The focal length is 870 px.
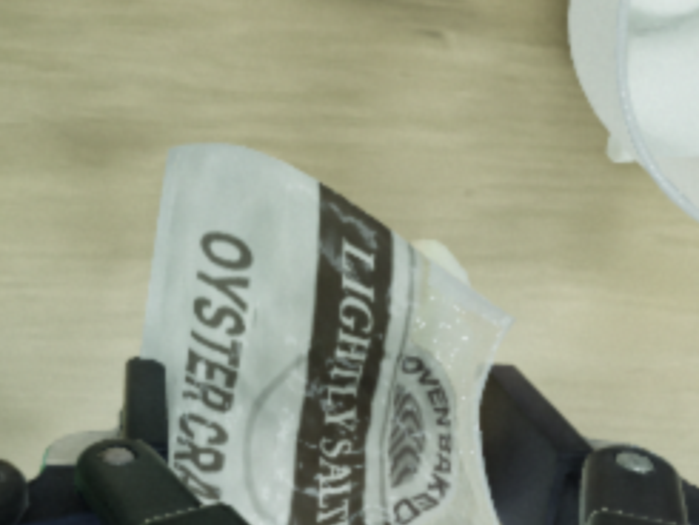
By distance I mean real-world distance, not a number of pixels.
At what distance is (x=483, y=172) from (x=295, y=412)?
0.117 m

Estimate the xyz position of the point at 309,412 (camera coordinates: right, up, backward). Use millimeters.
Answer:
(-7, -25, -147)

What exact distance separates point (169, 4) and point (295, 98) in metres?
0.039

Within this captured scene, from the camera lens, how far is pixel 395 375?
0.142 m

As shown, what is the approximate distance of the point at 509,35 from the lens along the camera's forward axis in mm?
237

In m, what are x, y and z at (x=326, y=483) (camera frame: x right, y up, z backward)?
(-0.004, -0.038, -0.151)

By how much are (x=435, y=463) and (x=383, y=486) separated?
1.1cm

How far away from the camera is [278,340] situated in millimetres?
145

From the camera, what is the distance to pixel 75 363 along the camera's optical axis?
0.780ft

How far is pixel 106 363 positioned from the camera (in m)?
0.240

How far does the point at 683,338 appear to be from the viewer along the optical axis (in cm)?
27.3

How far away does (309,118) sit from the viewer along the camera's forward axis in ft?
0.762

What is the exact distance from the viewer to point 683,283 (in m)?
0.268

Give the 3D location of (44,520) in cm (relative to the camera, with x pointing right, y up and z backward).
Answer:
(-4.0, -3.4, -10.7)

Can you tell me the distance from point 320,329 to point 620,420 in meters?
0.162

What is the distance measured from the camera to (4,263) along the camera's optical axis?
226mm
